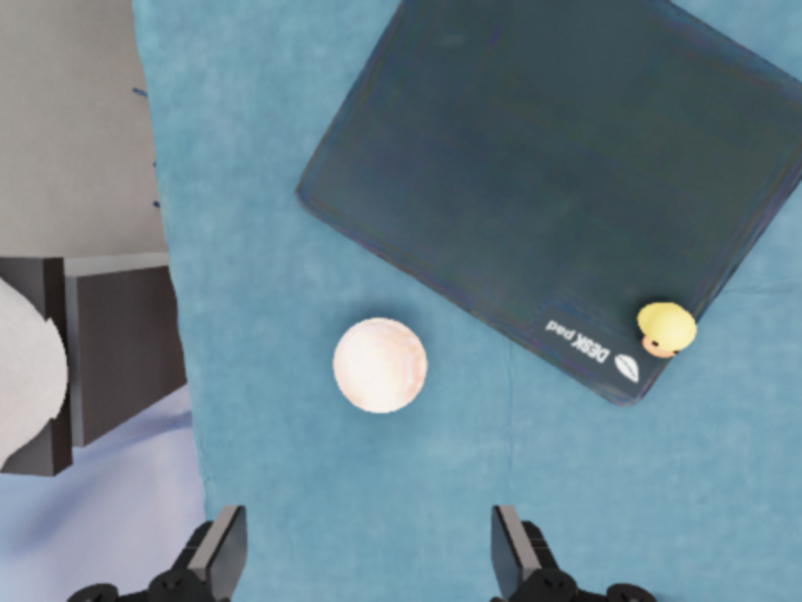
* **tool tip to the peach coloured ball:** 16.2cm.
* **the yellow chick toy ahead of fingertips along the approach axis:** 16.7cm.
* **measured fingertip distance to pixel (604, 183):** 29.1cm.
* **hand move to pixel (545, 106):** Right 11.6cm, up 18.7cm, forward 20.8cm.
